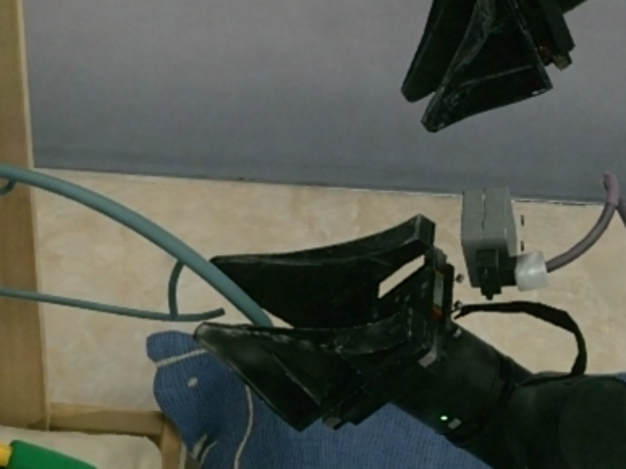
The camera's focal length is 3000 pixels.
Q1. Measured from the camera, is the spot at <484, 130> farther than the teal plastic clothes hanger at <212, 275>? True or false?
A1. True.

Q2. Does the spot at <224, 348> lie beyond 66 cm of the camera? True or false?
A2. True.

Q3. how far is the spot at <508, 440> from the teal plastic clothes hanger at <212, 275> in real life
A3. About 18 cm.

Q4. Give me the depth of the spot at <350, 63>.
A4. About 226 cm.

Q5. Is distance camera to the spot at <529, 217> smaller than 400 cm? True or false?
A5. True.

